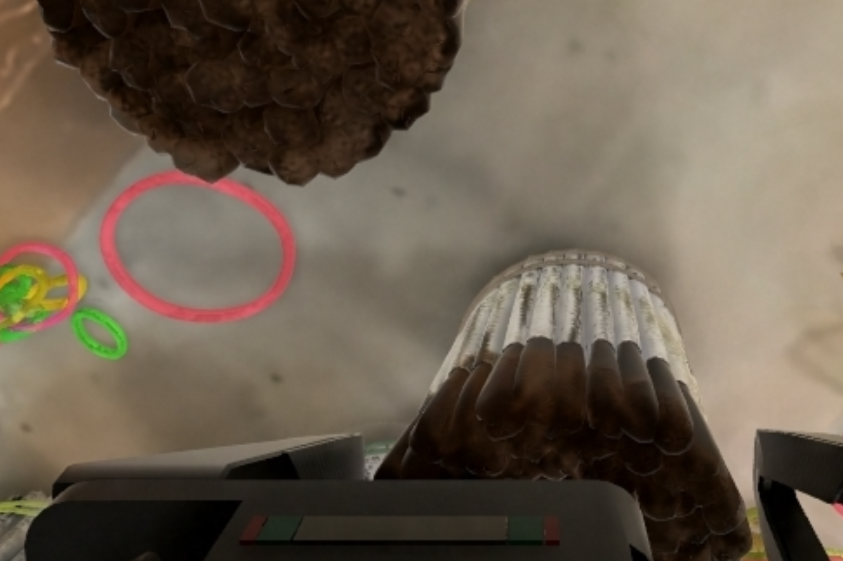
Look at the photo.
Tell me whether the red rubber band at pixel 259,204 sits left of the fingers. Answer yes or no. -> Yes.
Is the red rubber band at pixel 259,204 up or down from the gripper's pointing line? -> Up.
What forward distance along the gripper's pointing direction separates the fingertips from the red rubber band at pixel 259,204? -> 0.020 metres.
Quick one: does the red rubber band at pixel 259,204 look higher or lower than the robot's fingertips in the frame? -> Higher.
